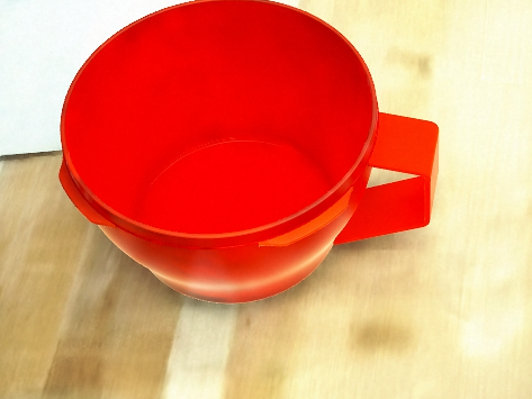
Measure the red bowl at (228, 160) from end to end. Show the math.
True size ≈ 13.9 cm
Endpoints: (139, 264), (351, 44)
Size in pixels = √((351 - 139)² + (264 - 44)²) = 306 px
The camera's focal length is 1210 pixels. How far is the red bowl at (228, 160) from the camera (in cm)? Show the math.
Distance = focal length · true size / size in pixels = 1210 · 13.9 / 306 = 55.0 cm
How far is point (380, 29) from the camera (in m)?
0.664
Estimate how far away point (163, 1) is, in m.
0.673
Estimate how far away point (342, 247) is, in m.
0.577
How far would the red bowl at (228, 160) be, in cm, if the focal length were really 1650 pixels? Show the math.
Distance = focal length · true size / size in pixels = 1650 · 13.9 / 306 = 75.0 cm
